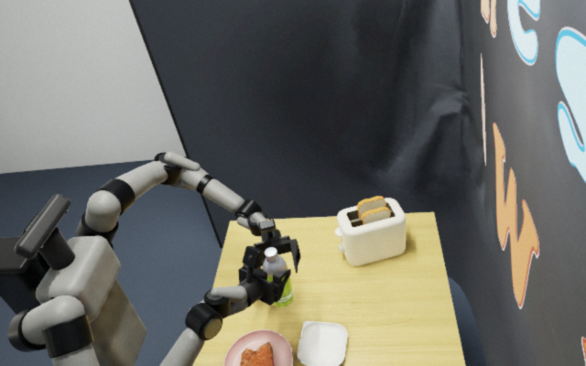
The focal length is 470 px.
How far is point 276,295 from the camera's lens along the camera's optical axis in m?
1.127

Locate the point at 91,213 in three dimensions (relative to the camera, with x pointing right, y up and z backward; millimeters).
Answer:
(-509, -77, -1184)

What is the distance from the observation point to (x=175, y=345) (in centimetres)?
100.1

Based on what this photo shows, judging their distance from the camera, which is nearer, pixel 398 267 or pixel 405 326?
pixel 405 326

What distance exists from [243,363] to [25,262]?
0.629 meters

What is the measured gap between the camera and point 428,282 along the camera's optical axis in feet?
4.821

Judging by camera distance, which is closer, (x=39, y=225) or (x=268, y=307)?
(x=39, y=225)

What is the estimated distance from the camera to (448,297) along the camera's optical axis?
141.4cm

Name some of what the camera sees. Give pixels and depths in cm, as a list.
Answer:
- white square tray (311, 346): 135.7 cm
- pink plate (231, 357): 136.1 cm
- toast slice (371, 216): 148.6 cm
- white toaster (380, 244): 151.7 cm

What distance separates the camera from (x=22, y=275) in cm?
112.0

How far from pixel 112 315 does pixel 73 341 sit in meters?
0.306

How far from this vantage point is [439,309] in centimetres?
138.7

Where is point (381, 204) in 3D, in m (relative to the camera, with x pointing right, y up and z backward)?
(0.285, -0.069, -1.513)

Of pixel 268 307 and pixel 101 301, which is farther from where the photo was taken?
pixel 268 307

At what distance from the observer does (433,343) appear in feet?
4.284

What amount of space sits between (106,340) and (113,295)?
11.7 cm

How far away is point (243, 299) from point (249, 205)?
379 millimetres

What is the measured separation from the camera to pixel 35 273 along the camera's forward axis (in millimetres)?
1162
